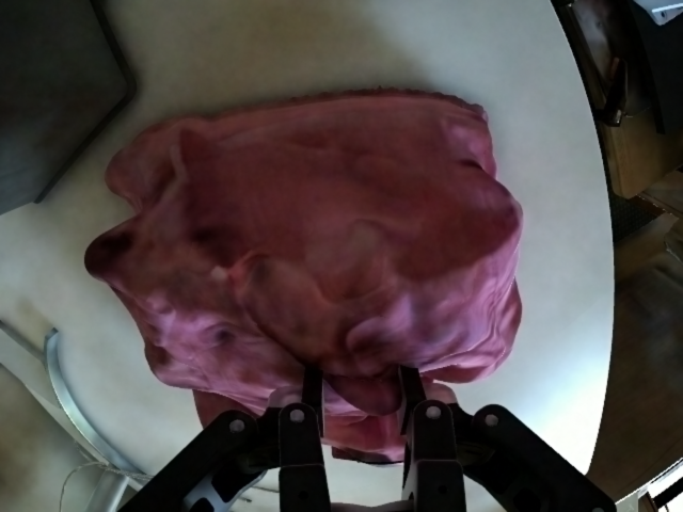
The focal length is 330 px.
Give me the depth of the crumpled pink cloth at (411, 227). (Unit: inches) Approximately 4.3 inches.
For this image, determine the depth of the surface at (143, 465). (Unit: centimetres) Approximately 34.1 centimetres.
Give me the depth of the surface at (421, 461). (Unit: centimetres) Approximately 7.2 centimetres.
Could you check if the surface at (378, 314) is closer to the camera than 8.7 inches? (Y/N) Y.
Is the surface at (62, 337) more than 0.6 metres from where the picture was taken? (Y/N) N.
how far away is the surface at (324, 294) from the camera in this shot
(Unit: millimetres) Approximately 91 millimetres.
